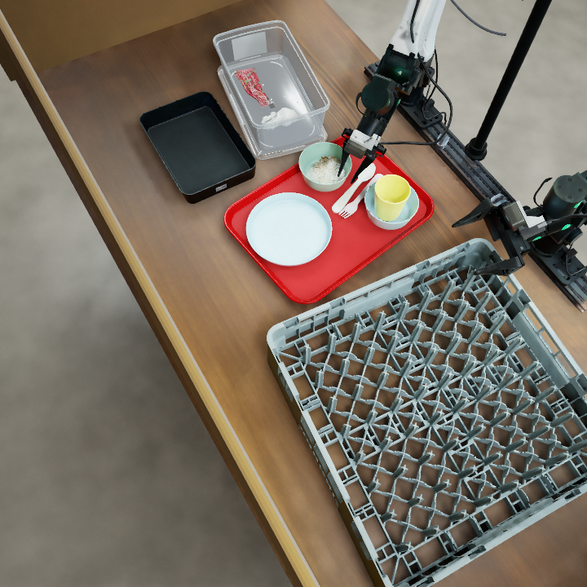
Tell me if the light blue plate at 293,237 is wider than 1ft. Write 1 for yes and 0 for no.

0

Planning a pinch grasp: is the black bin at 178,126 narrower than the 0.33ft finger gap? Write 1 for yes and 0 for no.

0

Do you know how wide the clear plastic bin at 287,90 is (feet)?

0.6

